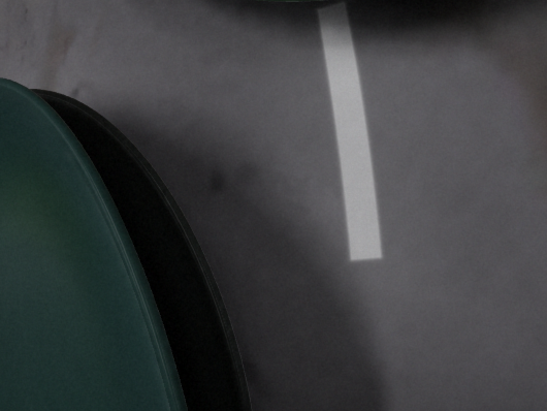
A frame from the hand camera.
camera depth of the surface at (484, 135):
0.097 m
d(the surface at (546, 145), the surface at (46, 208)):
0.115 m
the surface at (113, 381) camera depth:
0.107 m
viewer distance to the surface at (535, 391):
0.090 m
